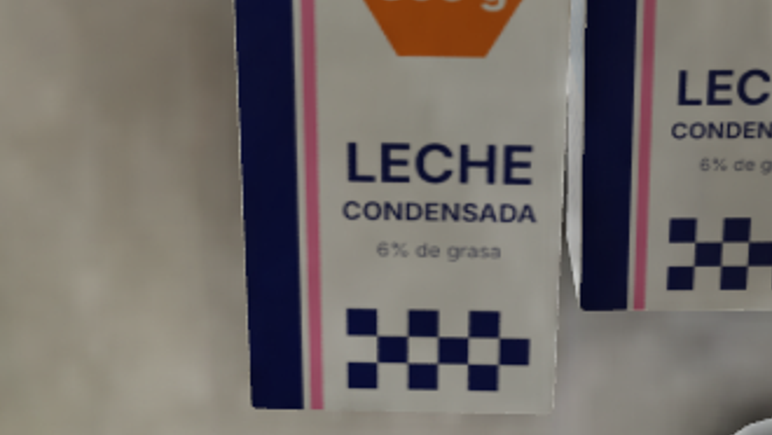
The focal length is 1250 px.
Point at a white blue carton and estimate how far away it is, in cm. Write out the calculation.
Location: (405, 309)
Opposite edges: (238, 106), (566, 111)
Size in pixels = sqrt((566 - 238)^2 + (111 - 106)^2) = 328 px
Real size ≈ 6.1 cm
Depth = focal length * real size / size in pixels = 1250 * 6.1 / 328 = 23.2 cm
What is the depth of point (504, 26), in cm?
22.7
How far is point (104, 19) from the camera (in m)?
0.309
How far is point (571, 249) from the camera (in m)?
0.306
